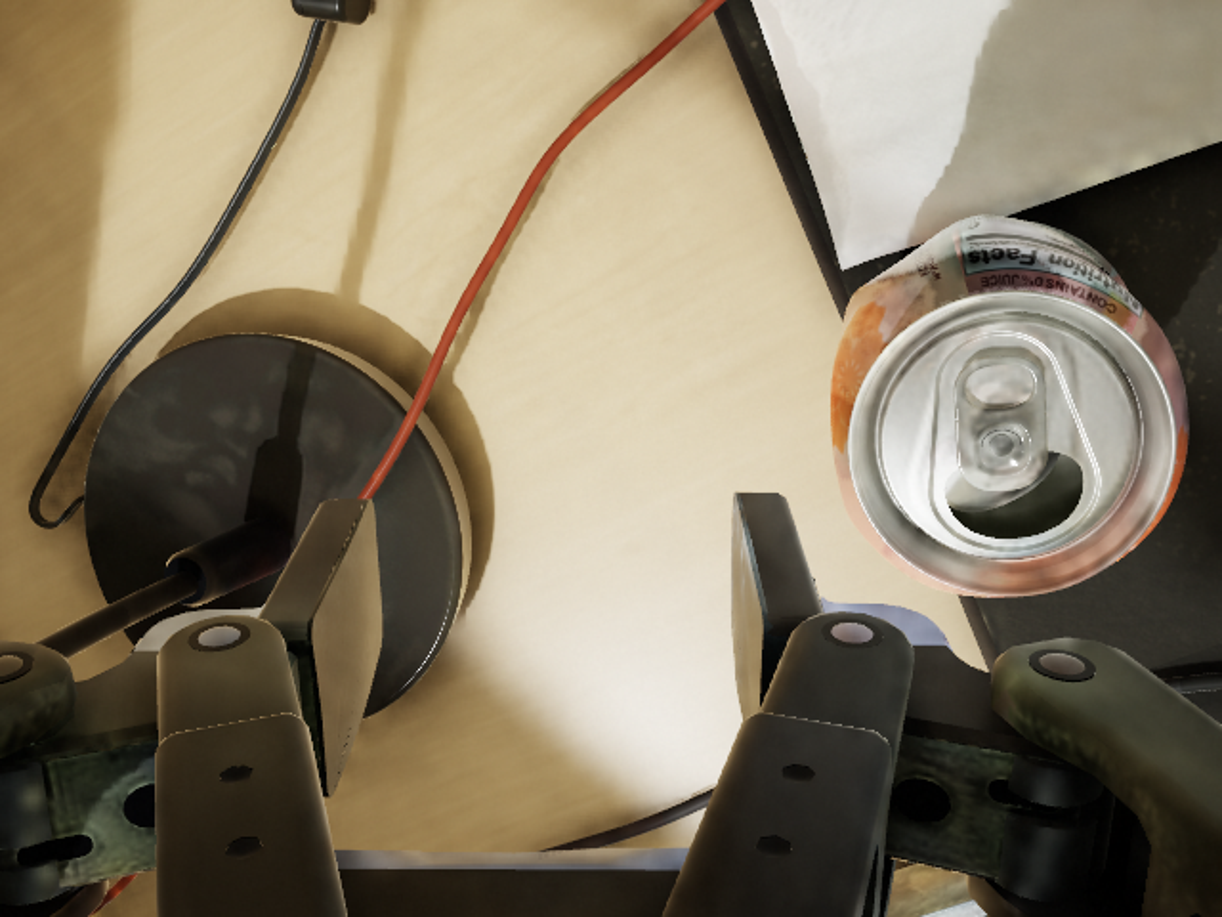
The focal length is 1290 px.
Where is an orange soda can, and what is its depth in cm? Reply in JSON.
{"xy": [980, 341], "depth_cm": 22.1}
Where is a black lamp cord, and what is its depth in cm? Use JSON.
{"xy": [92, 398], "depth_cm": 39.4}
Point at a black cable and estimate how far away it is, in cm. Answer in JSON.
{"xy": [653, 822], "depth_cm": 38.5}
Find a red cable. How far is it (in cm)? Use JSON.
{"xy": [484, 268], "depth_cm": 34.3}
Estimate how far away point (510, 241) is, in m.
0.360
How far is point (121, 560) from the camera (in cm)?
39.3
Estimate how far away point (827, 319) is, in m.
0.343
